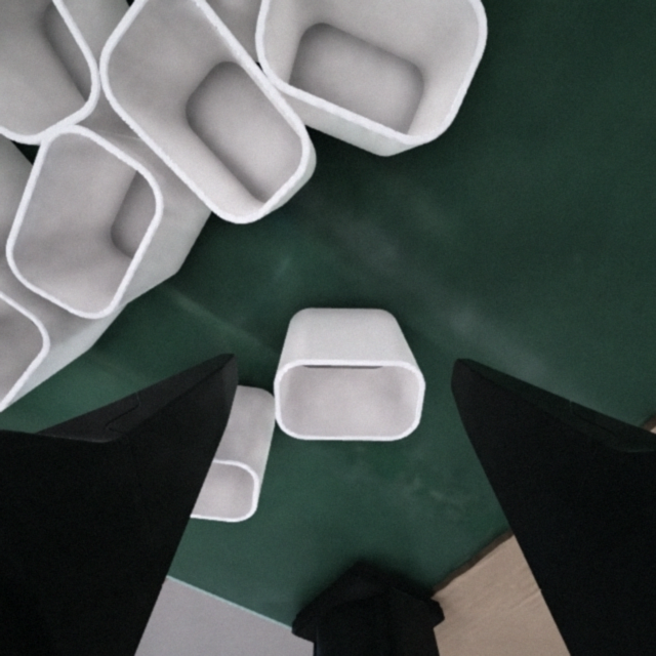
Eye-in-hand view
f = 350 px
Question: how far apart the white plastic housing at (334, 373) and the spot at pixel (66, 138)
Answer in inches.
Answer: 4.1 inches.

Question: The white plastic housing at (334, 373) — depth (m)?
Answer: 0.137 metres.

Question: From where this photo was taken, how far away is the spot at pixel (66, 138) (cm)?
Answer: 7.6 centimetres.

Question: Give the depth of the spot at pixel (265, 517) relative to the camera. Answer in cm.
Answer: 17.8 centimetres.

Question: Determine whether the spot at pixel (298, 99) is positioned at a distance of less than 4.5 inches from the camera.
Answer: Yes.

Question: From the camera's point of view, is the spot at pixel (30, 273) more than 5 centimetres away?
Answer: Yes.

